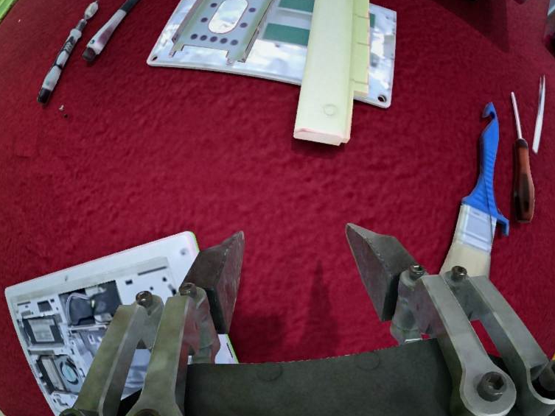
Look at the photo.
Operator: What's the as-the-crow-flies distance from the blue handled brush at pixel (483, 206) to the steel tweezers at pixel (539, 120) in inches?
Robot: 6.4 inches
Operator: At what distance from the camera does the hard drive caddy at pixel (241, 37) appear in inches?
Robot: 7.7 inches
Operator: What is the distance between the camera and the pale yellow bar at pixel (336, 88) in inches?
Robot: 6.8 inches
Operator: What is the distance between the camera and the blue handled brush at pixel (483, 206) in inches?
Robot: 7.0 inches
